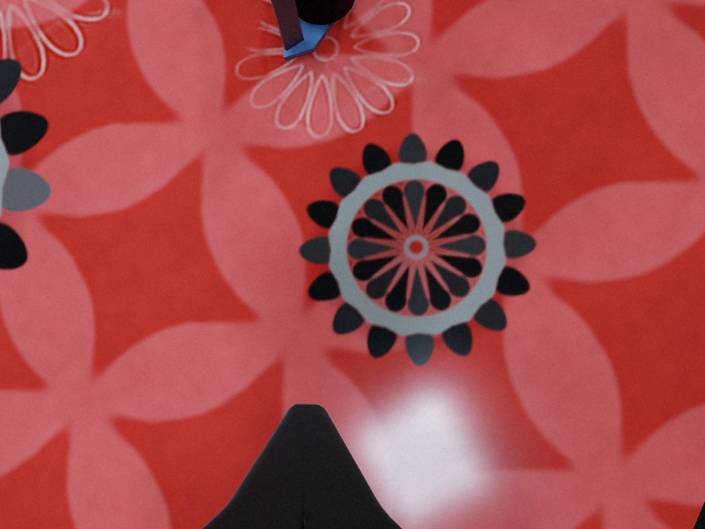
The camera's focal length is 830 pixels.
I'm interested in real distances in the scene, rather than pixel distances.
The distance from the spot at pixel (308, 433) to the spot at pixel (248, 512) is 0.023m.
The Euclidean distance from the spot at pixel (254, 503) to the spot at pixel (332, 16) measures 0.188m.
When the spot at pixel (308, 433) and the spot at pixel (254, 503) are compared by camera distance, the farther is the spot at pixel (308, 433).
The spot at pixel (326, 470) has a depth from the camera of 0.088m.
The camera sees the spot at pixel (332, 16) at a depth of 0.241m.
